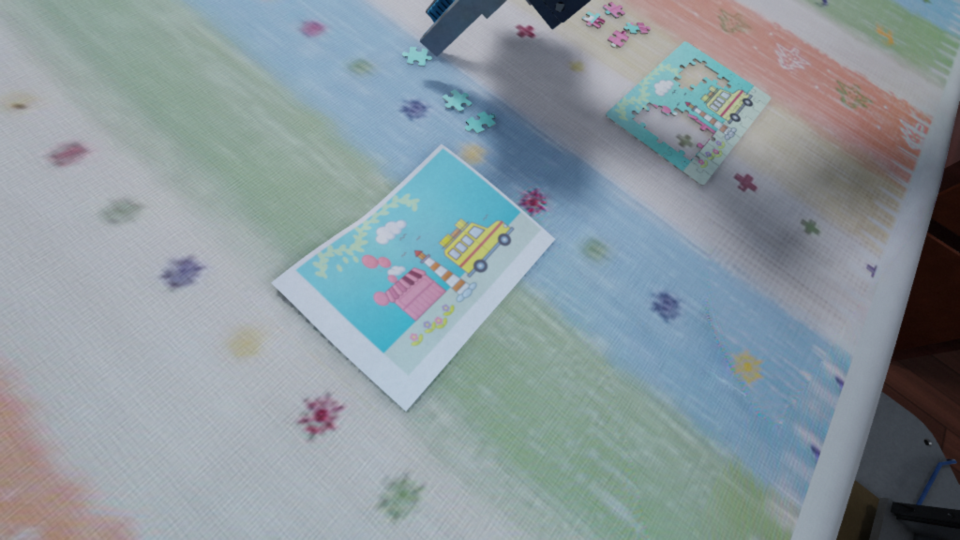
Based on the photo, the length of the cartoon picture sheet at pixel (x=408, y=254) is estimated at 15 cm.
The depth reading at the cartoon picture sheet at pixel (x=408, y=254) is 25 cm.
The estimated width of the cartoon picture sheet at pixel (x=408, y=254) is 11 cm.
